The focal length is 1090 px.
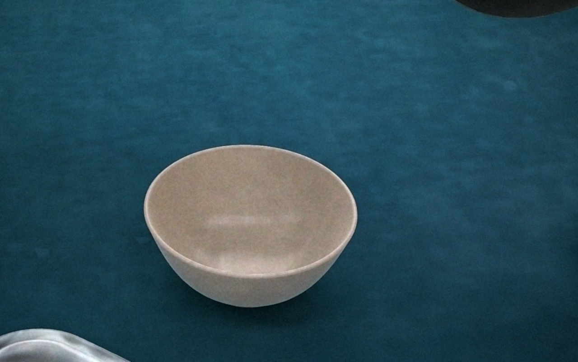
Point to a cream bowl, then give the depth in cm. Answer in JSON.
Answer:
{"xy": [259, 213], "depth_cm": 66.6}

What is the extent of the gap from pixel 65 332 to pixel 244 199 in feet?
0.484

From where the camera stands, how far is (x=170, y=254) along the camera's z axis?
22.87 inches

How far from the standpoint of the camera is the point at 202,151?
2.140 ft

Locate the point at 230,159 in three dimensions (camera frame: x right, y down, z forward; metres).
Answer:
(-0.036, -0.013, 0.660)

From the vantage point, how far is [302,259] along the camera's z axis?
25.27 inches

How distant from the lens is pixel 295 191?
0.661 m

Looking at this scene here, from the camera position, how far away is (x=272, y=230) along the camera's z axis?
662 mm

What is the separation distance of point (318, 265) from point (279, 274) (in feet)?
0.076

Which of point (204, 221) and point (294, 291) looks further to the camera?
point (204, 221)

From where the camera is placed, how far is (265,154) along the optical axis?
2.169ft

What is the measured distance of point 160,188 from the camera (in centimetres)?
63.0

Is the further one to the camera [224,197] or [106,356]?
[224,197]

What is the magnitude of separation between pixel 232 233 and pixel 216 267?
30 mm

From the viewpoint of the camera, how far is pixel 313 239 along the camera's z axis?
64.7cm

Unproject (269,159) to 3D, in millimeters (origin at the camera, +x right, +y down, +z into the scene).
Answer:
(-12, -13, 662)

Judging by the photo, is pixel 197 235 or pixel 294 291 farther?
pixel 197 235

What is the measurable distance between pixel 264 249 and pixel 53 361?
0.148m
